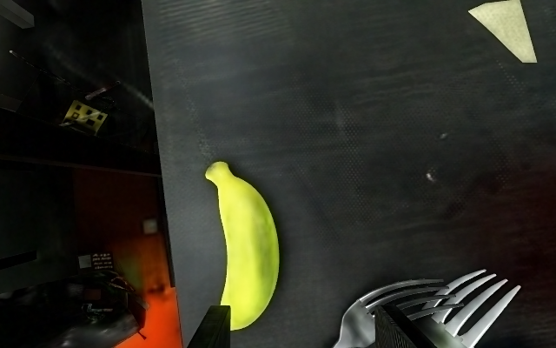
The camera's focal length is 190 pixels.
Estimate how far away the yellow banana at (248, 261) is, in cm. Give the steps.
Real span ~ 7.4 cm
Opposite edges: (238, 177), (255, 320)
Span in pixels = sqrt((255 - 238)**2 + (320 - 177)**2) = 144 px
Distance = focal length * real span / span in pixels = 190 * 7.4 / 144 = 9.8 cm
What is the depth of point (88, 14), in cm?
94.7
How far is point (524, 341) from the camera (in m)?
0.122
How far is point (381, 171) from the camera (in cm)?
13.1
